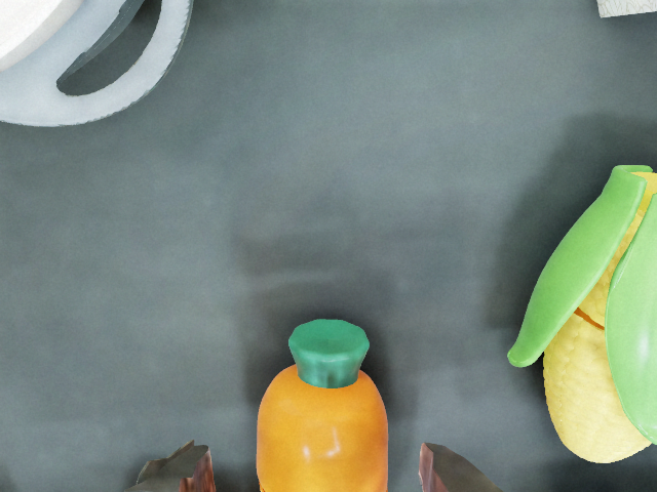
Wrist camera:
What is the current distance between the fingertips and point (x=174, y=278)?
2.5 inches
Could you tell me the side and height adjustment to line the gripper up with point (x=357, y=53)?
Right: 0.4 inches and up: 4.1 inches
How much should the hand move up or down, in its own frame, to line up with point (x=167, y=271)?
Up: 1.8 inches
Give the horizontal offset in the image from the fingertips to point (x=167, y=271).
Left: 1.6 inches
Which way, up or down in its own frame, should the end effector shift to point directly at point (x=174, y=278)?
Up
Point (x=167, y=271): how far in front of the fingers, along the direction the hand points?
0.9 inches
